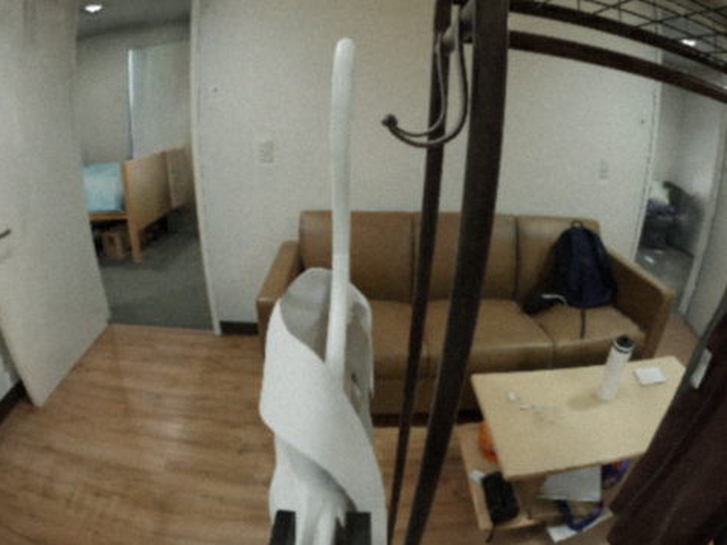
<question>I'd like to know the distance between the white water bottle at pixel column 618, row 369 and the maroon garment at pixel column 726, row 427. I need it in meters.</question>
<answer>0.77 metres</answer>
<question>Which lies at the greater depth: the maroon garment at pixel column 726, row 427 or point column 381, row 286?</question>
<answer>point column 381, row 286</answer>
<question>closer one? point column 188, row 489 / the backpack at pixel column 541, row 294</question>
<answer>point column 188, row 489</answer>
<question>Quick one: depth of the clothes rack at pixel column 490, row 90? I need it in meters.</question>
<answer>0.17 metres</answer>
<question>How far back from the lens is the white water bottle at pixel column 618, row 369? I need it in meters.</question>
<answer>1.16 metres</answer>
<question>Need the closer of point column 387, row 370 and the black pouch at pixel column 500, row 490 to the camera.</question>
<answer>the black pouch at pixel column 500, row 490</answer>
